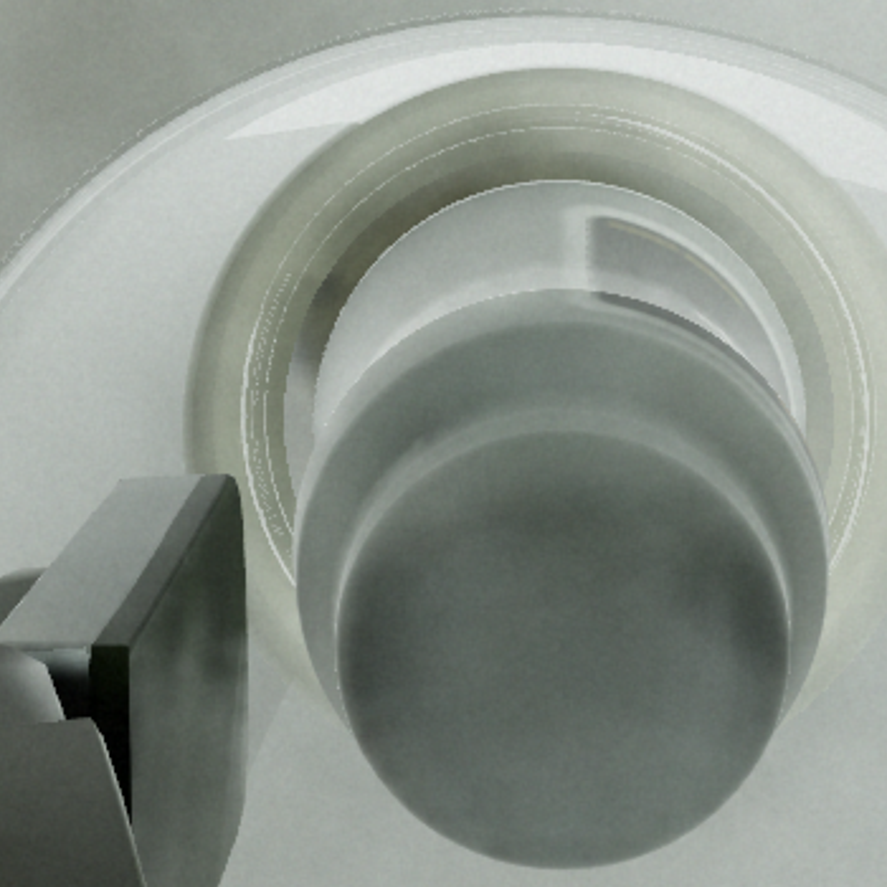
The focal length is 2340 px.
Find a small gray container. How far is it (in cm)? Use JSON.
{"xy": [475, 401], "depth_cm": 15.2}
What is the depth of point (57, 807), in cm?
7.2
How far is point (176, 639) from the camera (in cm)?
11.9
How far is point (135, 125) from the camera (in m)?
0.21
